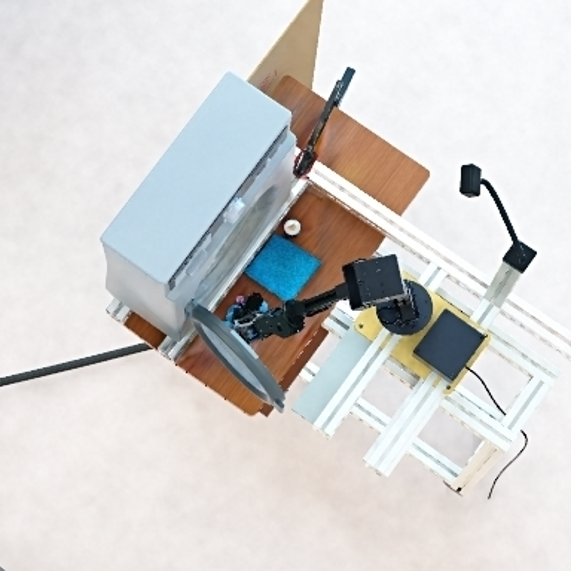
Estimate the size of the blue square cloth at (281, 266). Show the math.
Physical size ≈ 10.2 cm
Edge pixels: (261, 251), (304, 283)
Apparent size = sqrt((304 - 261)^2 + (283 - 251)^2) = 54 px
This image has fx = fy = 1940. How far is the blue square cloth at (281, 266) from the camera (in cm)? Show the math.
Depth = focal length * physical size / apparent size = 1940 * 10.2 / 54 = 366.4 cm
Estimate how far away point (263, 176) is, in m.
3.324
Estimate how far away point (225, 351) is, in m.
3.489
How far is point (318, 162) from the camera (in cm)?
367.9
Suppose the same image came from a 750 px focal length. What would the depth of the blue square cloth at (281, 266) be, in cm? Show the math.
Depth = focal length * physical size / apparent size = 750 * 10.2 / 54 = 141.7 cm
